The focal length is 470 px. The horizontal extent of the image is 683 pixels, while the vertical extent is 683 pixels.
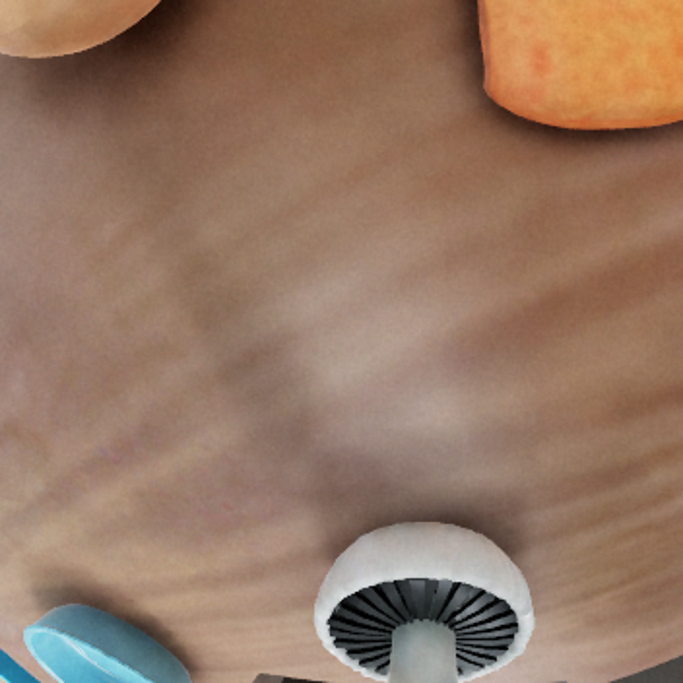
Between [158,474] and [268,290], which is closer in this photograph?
[268,290]

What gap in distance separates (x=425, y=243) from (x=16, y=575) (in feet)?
0.609

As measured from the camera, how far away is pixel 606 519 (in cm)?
8.4

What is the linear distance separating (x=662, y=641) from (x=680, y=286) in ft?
0.375

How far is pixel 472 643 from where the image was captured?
79mm

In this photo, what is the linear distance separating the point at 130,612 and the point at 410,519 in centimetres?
10.6

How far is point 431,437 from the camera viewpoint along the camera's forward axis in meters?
0.084

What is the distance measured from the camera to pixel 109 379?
0.092 meters

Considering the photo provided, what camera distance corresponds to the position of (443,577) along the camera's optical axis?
0.072m

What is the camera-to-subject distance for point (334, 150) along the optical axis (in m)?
0.069

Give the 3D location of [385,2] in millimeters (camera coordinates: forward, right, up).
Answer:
(59, 4, 51)

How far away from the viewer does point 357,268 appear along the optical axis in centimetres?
7.5

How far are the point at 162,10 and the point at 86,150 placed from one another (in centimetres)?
2.8

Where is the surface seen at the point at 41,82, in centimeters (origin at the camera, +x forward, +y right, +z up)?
(7.1, -6.1, 5.1)

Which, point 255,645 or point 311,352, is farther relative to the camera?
point 255,645

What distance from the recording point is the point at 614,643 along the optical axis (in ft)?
0.330

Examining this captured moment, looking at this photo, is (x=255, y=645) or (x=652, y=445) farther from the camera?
(x=255, y=645)
